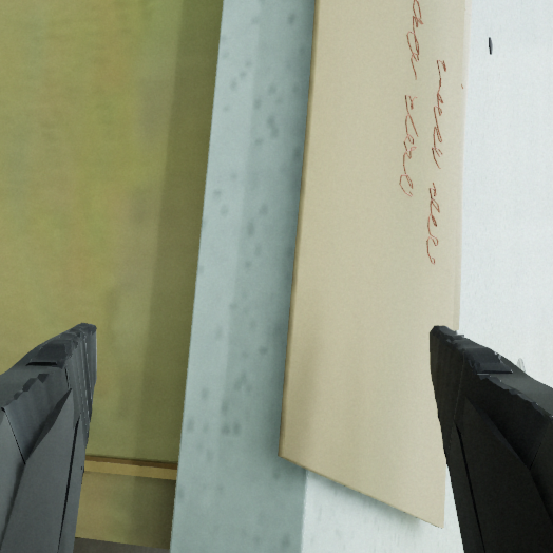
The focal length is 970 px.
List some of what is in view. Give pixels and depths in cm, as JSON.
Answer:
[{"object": "flat tan sheet", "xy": [399, 24], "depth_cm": 27.9}]

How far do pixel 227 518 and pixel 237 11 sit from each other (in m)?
0.13

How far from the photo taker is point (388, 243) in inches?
10.61

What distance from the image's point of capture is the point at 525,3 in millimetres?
691

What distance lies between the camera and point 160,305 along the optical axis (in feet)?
0.89

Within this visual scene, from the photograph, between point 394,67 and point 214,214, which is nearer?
point 214,214

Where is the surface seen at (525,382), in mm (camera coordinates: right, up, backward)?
(45, -19, -177)

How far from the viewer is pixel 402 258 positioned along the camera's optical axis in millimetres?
283

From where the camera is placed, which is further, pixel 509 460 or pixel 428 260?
pixel 428 260

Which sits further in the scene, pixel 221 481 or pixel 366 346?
pixel 366 346

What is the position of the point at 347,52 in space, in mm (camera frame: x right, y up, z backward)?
(17, 54, -235)

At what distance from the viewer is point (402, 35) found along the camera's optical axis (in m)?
0.28

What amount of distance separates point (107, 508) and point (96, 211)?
85mm

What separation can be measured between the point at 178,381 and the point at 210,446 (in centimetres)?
3.9

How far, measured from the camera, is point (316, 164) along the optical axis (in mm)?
214

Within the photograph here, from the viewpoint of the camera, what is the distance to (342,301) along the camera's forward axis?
0.761 ft

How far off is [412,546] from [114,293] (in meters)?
0.14

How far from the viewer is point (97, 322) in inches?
10.91
